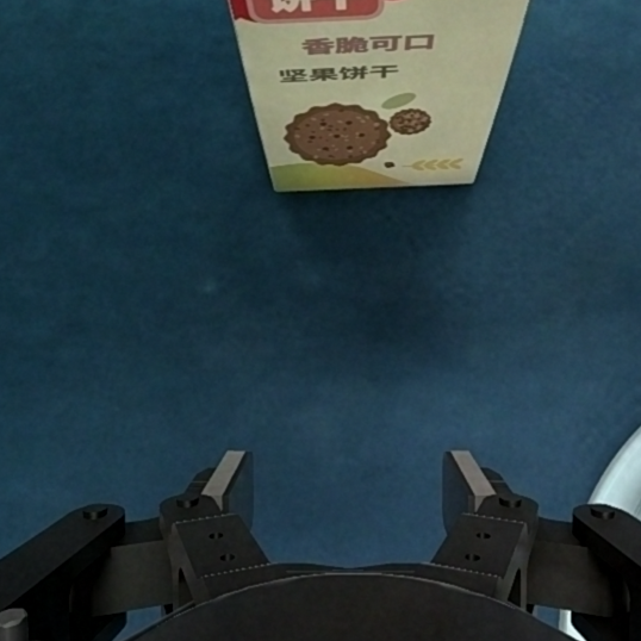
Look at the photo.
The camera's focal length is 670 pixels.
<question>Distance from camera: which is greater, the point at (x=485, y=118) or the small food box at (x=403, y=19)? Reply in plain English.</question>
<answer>It would be the point at (x=485, y=118).</answer>
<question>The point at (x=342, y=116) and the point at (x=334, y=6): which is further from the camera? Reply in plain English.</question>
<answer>The farther one is the point at (x=342, y=116).</answer>
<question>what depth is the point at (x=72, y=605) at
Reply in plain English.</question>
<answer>Maybe 14.3 centimeters.</answer>
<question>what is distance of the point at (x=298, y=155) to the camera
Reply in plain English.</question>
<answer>I'd say 30.1 centimeters.</answer>
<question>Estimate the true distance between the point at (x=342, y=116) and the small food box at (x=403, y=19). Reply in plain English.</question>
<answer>They're about 5.8 centimeters apart.</answer>
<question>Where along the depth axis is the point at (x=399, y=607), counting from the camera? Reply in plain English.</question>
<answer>Close to 5.9 centimeters.</answer>
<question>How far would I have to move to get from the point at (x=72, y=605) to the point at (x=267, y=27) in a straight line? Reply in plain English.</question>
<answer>The distance is about 18.1 centimeters.</answer>
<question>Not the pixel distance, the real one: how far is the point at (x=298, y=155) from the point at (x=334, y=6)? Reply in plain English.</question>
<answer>They're about 9.1 centimeters apart.</answer>
